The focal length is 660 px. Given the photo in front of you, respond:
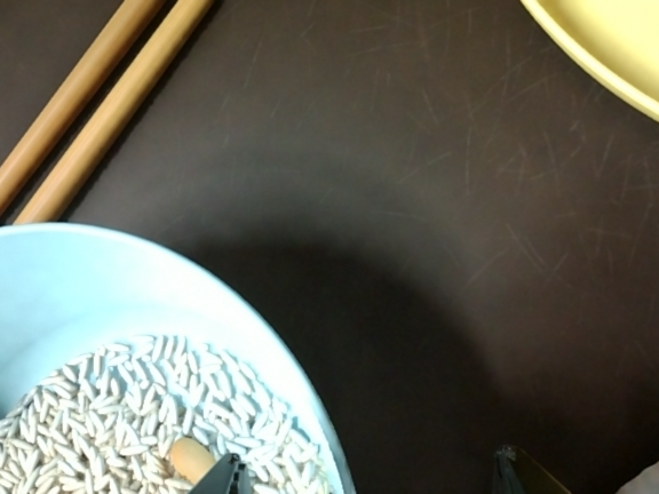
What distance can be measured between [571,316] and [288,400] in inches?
2.54

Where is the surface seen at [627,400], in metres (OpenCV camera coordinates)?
(0.062, 0.032, 0.135)

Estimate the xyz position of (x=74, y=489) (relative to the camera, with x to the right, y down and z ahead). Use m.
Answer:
(-0.056, 0.054, 0.146)

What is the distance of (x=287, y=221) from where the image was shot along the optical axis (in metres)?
0.159

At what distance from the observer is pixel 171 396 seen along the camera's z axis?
15.3 centimetres

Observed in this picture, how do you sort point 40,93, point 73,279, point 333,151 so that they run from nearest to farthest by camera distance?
point 73,279, point 333,151, point 40,93

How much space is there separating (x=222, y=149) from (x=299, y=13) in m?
0.040

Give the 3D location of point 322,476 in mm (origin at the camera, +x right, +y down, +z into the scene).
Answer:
(-2, 49, 140)

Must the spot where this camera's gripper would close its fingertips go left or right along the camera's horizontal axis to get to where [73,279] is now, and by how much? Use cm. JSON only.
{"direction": "left", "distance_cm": 5.9}

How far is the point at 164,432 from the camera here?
148 mm

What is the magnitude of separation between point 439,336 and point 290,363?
5.3cm

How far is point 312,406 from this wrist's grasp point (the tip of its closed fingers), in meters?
0.015

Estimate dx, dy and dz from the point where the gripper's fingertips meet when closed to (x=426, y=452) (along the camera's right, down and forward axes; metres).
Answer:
(0.016, 0.009, 0.048)

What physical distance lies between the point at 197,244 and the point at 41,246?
0.044 metres

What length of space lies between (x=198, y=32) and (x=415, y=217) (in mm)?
77

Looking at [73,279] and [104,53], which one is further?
[104,53]

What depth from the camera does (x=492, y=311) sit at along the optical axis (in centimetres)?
14.5

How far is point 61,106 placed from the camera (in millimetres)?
171

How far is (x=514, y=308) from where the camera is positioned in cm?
14.4

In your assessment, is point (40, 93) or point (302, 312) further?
point (40, 93)

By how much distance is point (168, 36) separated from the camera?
16.8cm

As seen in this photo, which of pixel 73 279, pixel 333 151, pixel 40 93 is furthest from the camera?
pixel 40 93

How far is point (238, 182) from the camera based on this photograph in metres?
0.164

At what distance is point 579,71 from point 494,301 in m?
0.057

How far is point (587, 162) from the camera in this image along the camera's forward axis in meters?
0.146

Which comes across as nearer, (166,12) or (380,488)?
(380,488)
